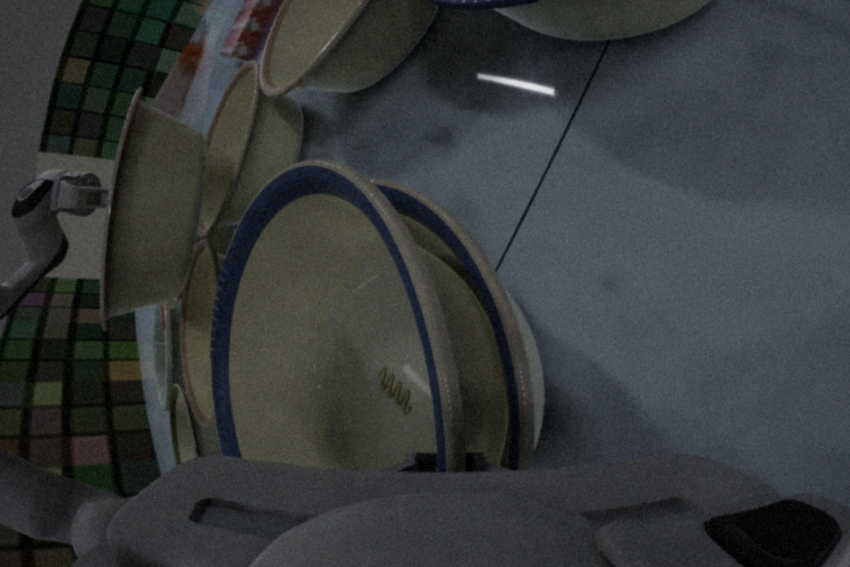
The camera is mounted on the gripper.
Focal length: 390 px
What planar move lines the claw up with the pink rimmed cream basin at (136, 212), no forward motion? The alignment correction needed for the pink rimmed cream basin at (136, 212) in the gripper frame is 35.2 cm to the left and 19.5 cm up.
From the fingertips, how far forward (along the gripper axis) is the pink rimmed cream basin at (136, 212)? The along-axis distance from the fingertips to the pink rimmed cream basin at (136, 212) works out to 15.2 cm.
